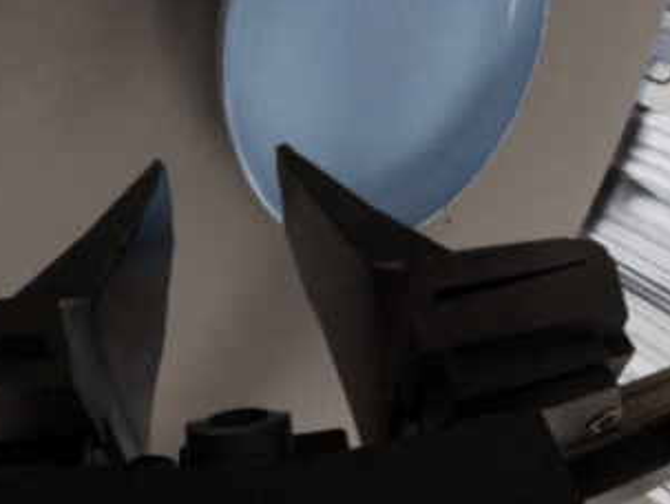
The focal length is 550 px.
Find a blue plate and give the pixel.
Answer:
(392, 65)

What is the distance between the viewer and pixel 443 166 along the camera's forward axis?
29.1cm

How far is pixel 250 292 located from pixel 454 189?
119 millimetres

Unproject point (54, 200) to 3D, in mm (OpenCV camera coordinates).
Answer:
(-96, -16, 172)

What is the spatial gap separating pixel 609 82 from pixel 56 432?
0.503m

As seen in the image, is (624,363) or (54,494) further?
(624,363)

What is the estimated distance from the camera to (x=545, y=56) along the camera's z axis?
1.110 feet

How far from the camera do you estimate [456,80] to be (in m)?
0.276

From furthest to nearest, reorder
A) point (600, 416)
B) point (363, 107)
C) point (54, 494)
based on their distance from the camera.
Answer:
1. point (363, 107)
2. point (600, 416)
3. point (54, 494)

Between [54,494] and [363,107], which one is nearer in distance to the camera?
[54,494]

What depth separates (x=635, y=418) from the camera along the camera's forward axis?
0.074 meters

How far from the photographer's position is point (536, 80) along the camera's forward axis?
345mm

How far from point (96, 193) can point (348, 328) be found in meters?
0.124

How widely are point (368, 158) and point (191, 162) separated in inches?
3.63

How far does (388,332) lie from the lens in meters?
0.079

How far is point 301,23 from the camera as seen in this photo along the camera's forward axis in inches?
7.66

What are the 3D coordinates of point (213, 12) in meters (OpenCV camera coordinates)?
(-0.041, -0.083, 0.174)

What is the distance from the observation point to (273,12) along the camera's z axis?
0.184 m
